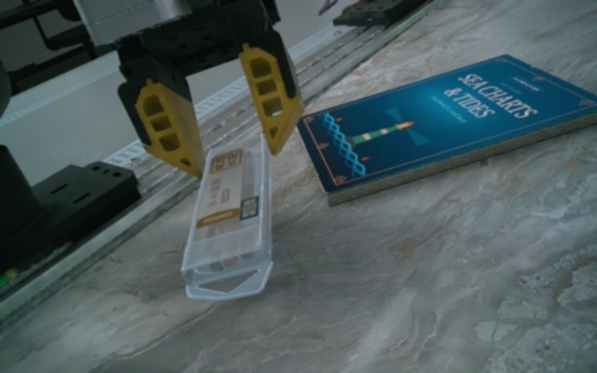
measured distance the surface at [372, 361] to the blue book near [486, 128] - 20.0 cm
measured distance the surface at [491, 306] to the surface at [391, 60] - 36.9 cm
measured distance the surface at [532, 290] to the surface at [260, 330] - 13.3 cm
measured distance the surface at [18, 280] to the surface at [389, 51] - 43.5 cm
